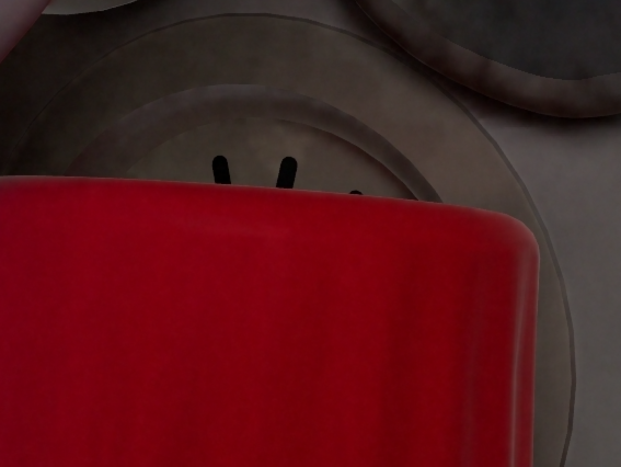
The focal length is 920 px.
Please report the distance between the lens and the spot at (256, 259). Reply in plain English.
The camera sees the spot at (256, 259) at a depth of 0.079 m.
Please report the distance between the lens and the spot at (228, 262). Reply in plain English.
The camera sees the spot at (228, 262) at a depth of 0.079 m.
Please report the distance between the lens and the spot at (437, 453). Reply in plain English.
The camera sees the spot at (437, 453) at a depth of 0.085 m.
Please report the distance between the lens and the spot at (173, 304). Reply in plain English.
The camera sees the spot at (173, 304) at a depth of 0.078 m.
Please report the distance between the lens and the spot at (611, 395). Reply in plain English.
The camera sees the spot at (611, 395) at a depth of 0.133 m.
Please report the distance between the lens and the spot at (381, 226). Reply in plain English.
The camera sees the spot at (381, 226) at a depth of 0.082 m.
